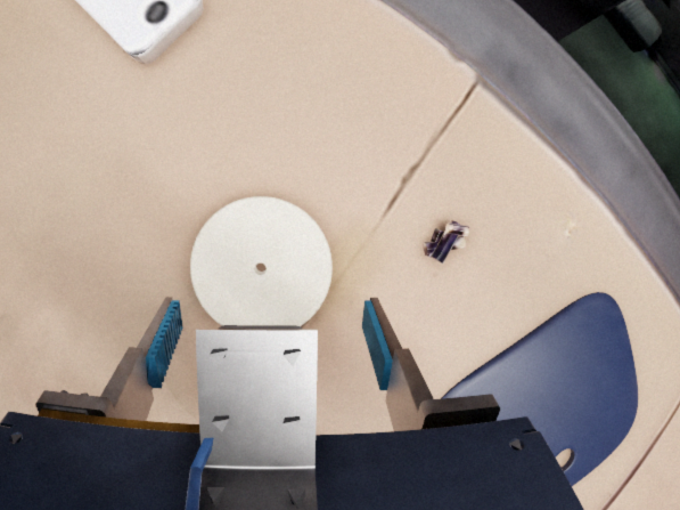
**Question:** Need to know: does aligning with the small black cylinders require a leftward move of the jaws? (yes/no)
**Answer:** No

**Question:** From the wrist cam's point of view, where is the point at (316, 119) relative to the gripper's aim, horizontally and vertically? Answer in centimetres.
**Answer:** right by 3.0, up by 7.9

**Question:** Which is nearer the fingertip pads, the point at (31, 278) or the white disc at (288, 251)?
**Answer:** white disc

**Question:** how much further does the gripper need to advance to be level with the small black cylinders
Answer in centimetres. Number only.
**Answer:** 10.8

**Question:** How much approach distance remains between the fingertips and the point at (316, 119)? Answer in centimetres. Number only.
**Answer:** 14.6

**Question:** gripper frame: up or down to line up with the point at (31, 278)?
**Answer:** down

